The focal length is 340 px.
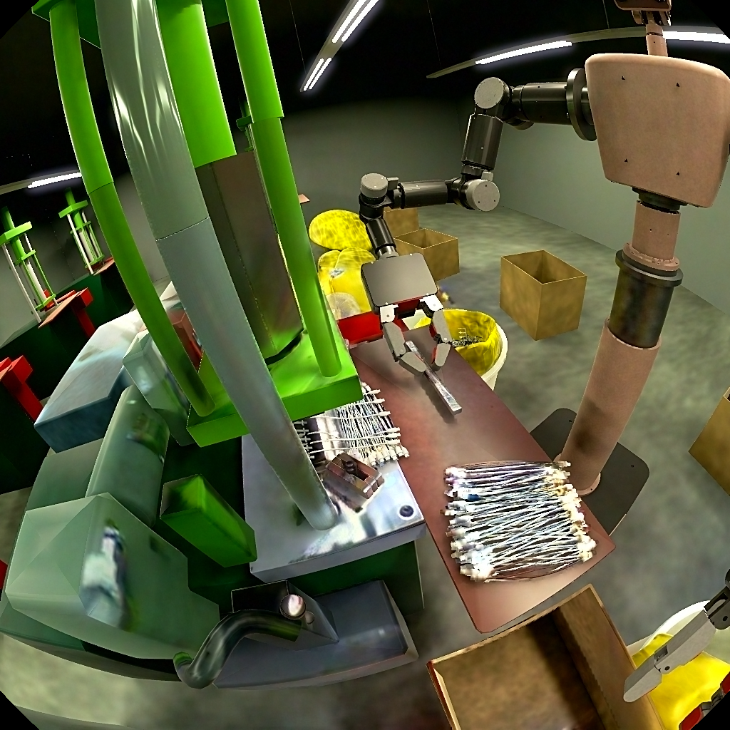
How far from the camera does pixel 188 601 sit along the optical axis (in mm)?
425

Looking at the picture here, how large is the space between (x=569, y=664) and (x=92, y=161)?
1.016m

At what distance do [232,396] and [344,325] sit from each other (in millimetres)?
753

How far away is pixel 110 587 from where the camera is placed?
274 mm

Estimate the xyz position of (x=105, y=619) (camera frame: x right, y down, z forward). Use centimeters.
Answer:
(-32.6, 32.0, 24.5)

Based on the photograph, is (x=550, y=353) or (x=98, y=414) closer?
(x=98, y=414)

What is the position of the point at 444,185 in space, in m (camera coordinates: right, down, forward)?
(0.190, -0.429, 0.714)

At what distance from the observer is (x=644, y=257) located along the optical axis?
18.97 inches

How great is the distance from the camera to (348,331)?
1.045 m

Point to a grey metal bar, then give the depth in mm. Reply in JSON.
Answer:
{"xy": [439, 387], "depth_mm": 619}

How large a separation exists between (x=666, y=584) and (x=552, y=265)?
205.2cm

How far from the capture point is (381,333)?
1071 millimetres

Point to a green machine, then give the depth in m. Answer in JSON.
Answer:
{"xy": [234, 531], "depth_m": 0.400}

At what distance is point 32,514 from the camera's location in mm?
322

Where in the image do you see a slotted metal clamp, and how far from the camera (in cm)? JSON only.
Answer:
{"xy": [348, 460], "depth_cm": 51.1}

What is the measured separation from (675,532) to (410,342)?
1.384 metres

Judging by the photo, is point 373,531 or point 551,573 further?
point 373,531

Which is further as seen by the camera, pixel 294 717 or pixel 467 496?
pixel 294 717

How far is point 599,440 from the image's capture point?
2.493 ft

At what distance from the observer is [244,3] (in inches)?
5.91
